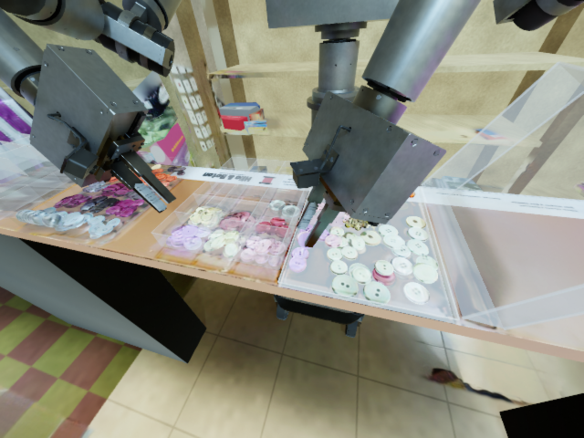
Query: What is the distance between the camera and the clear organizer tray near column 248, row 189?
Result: Approximately 38.0cm.
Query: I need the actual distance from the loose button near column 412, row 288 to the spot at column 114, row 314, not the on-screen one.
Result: Approximately 93.7cm.
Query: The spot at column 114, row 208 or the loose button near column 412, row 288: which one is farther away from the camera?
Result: The spot at column 114, row 208.
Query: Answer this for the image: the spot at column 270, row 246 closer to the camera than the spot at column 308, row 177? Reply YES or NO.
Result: NO.
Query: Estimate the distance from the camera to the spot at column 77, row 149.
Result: Approximately 22.3cm.
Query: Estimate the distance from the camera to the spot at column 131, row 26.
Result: Approximately 40.4cm.
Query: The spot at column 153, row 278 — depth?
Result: Approximately 80.8cm.
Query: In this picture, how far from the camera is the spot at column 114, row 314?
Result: Approximately 72.9cm.
